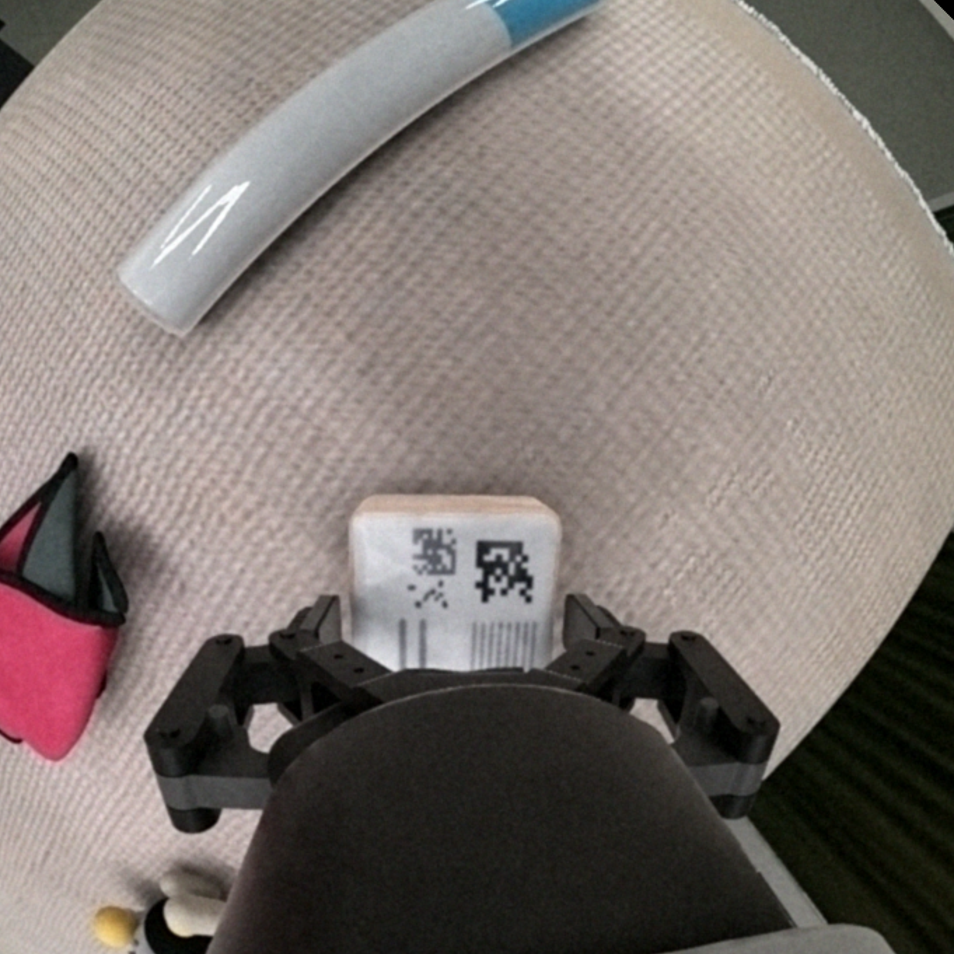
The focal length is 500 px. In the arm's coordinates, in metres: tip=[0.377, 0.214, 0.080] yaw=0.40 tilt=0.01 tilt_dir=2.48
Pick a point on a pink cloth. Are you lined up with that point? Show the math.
Pink cloth: pixel (16, 586)
Going straight down, the gripper lands at: (449, 584)
Error right in the image ≈ -0.222 m
Error up in the image ≈ 0.002 m
Image right, in the arm's axes = (cos(yaw), sin(yaw)) = (cos(0.40), sin(0.40)) = (0.921, 0.389)
Image up, in the arm's axes = (-sin(yaw), cos(yaw)) = (-0.389, 0.921)
Move = error right · image right + error up · image up = -0.222 · (0.921, 0.389) + 0.002 · (-0.389, 0.921) = (-0.205, -0.085) m
Target = tip + move = (0.377, 0.214) + (-0.205, -0.085) = (0.172, 0.129) m
Distance to move = √((-0.205)² + (-0.085)²) = 0.222 m
Lined up (within 0.02 m)? 0.222 ≥ 0.02, so no
